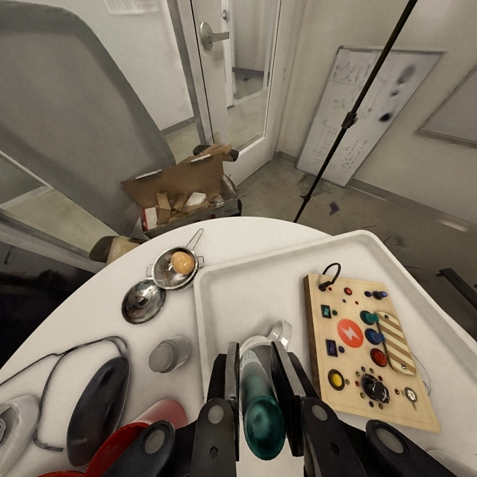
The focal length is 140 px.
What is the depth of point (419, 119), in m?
0.980
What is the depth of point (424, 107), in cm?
93.7
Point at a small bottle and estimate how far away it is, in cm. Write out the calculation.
Position in the image: (172, 353)
Endpoints: (149, 364), (189, 344)
Size in the image = √((189 - 149)² + (364 - 344)²) = 45 px
Physical size ≈ 7.3 cm
Depth = focal length × physical size / size in the image = 140 × 7.3 / 45 = 22.7 cm
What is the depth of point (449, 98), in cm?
85.4
